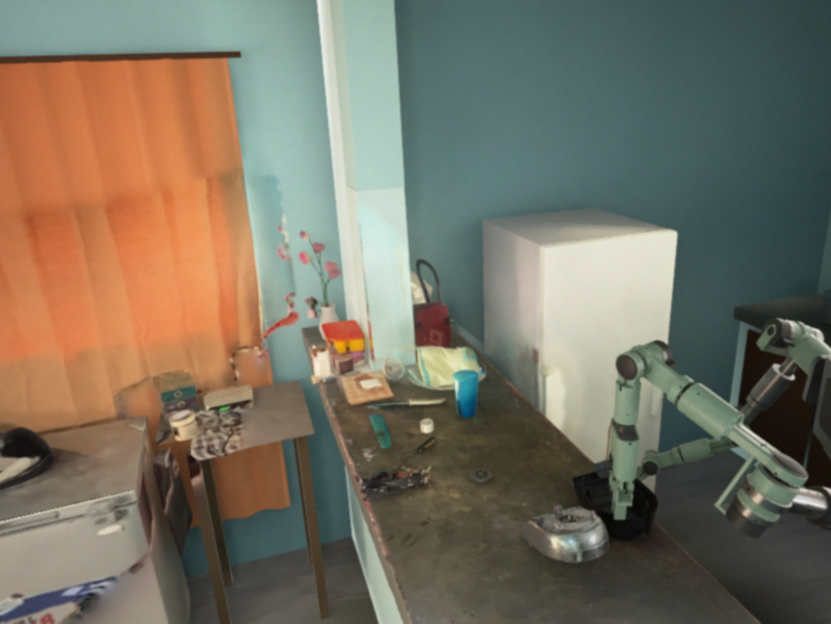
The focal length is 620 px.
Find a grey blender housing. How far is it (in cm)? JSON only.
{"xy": [563, 545], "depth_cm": 123.0}
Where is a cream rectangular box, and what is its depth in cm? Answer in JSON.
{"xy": [221, 406], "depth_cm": 241.5}
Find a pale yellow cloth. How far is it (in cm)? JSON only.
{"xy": [434, 363], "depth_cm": 209.2}
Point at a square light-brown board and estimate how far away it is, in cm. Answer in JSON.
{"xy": [376, 392], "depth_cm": 205.8}
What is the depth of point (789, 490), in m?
0.991
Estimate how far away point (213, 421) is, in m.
2.357
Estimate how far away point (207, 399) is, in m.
2.466
